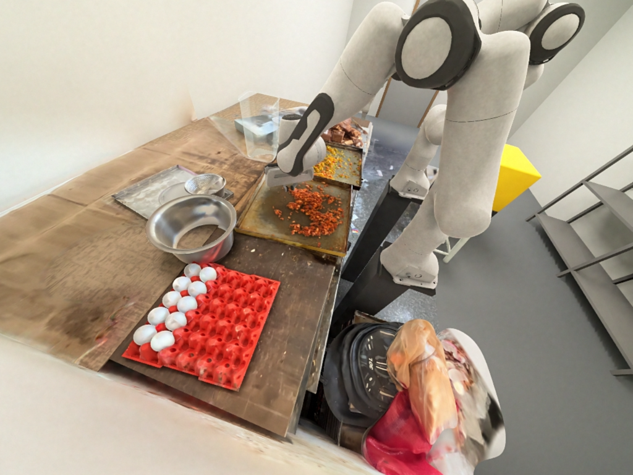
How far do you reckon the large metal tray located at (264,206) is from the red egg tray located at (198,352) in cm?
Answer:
56.4
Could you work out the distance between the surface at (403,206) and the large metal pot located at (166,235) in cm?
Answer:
111.0
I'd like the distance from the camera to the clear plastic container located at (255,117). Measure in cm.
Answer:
88.8
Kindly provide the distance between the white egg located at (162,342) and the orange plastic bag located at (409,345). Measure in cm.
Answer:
77.8
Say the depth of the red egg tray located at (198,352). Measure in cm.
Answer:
49.1
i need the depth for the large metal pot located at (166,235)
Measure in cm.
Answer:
62.5
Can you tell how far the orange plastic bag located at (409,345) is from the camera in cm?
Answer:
72.6
